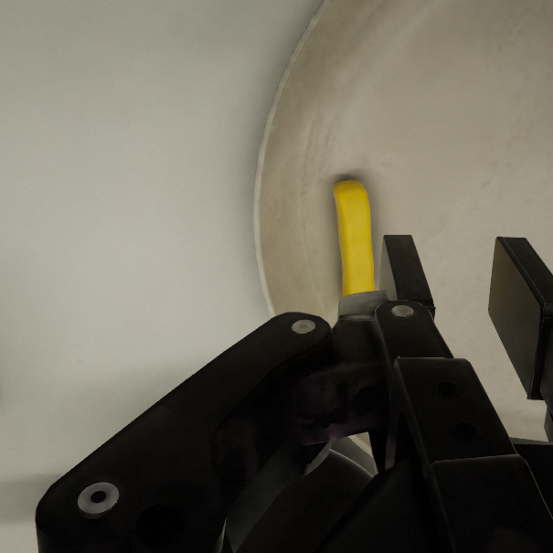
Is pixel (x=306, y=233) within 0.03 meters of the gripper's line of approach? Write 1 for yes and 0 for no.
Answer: 0
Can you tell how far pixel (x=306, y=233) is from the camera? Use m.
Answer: 0.258 meters
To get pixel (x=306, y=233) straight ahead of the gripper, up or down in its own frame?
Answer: down
